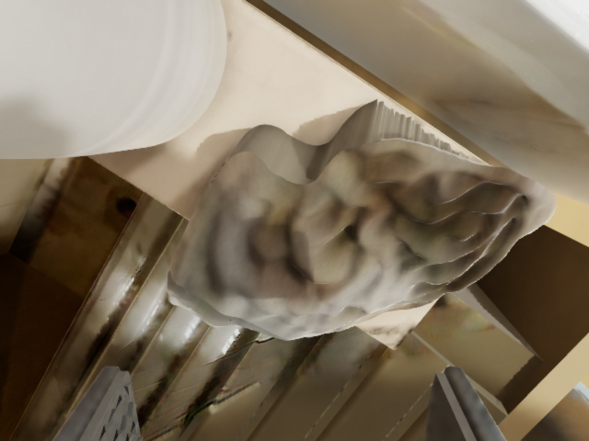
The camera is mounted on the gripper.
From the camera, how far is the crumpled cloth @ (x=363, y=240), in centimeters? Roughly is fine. About 16 centimeters
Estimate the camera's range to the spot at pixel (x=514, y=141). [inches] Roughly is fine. About 16 inches
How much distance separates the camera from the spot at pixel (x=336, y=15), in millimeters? About 369 millimeters
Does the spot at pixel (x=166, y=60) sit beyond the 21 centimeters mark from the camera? No
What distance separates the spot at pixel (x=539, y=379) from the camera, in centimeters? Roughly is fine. About 21 centimeters
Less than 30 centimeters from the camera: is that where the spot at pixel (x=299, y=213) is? Yes
